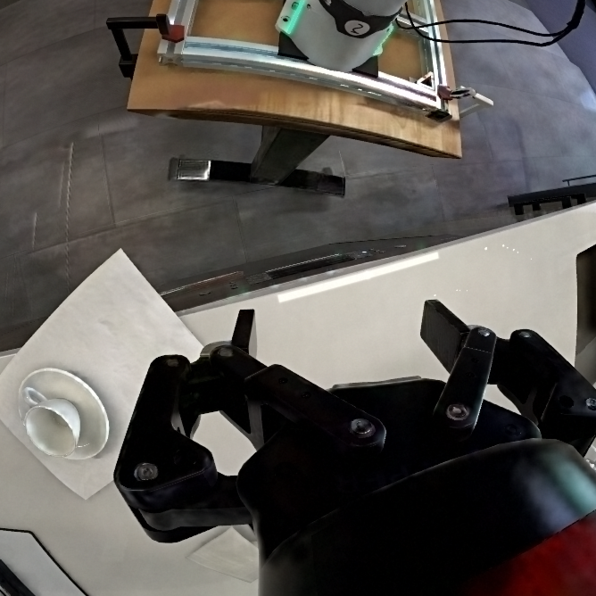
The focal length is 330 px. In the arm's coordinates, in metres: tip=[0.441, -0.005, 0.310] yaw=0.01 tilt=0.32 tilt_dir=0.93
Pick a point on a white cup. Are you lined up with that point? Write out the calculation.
White cup: at (62, 440)
Going straight down, the gripper lands at: (256, 275)
Gap right in the image ≈ -0.252 m
Gap up in the image ≈ -0.164 m
Image right, in the arm's axes = (cos(yaw), sin(yaw)) = (cos(0.01), sin(0.01)) = (1.000, 0.010)
Image up, in the arm's axes = (-sin(yaw), cos(yaw)) = (-0.010, 1.000)
Move = gap right × image right + gap up × image up = -0.252 × (1.000, 0.010) + (-0.164) × (-0.010, 1.000) = (-0.250, -0.167) m
New position = tip + move = (0.441, -0.005) + (-0.250, -0.167) = (0.191, -0.172) m
Distance to move = √((-0.250)² + (-0.167)²) = 0.301 m
Lined up (within 0.02 m)? 0.301 ≥ 0.02, so no
